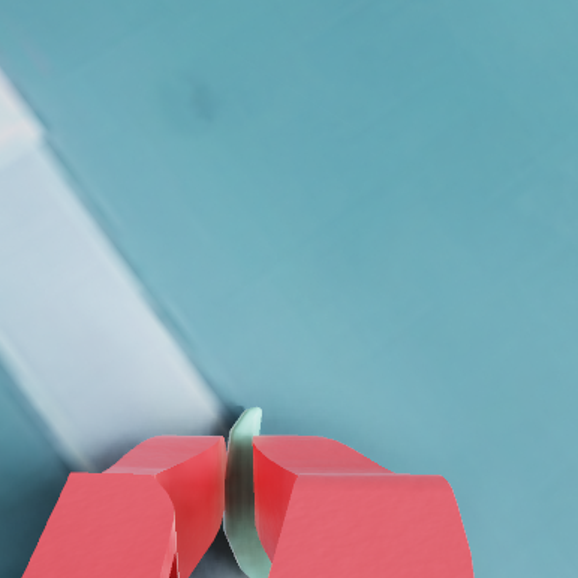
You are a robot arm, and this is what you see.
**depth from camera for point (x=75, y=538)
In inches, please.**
3.1 inches.

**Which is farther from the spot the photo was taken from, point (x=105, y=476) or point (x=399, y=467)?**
Point (x=399, y=467).

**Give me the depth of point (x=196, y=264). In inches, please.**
5.1 inches.

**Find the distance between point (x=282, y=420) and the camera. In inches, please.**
5.0 inches.

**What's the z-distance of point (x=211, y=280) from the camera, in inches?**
5.1 inches.

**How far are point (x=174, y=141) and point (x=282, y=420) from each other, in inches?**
1.6 inches.

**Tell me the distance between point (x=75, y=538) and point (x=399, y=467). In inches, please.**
2.4 inches.

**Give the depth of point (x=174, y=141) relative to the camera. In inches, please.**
5.2 inches.

